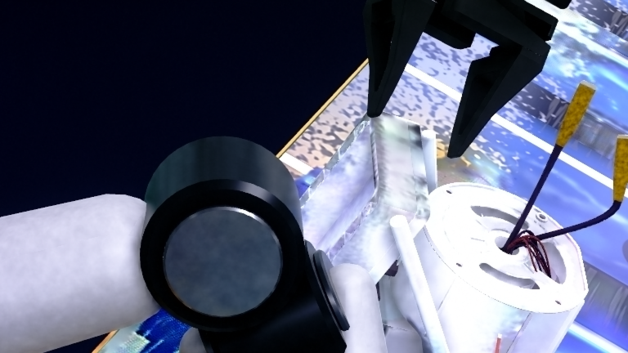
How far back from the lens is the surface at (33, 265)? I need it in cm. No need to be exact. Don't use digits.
eighty-one centimetres
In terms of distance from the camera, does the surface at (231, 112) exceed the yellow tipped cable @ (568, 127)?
yes
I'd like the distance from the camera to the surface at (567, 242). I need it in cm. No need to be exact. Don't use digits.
one hundred thirty-nine centimetres
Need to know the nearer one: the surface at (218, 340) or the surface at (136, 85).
the surface at (218, 340)
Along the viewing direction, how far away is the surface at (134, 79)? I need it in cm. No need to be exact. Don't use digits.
two hundred eighty-nine centimetres
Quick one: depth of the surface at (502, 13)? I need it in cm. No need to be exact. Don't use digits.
one hundred thirty centimetres
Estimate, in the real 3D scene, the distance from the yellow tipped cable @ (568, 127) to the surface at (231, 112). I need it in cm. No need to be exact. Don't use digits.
one hundred fifty-five centimetres
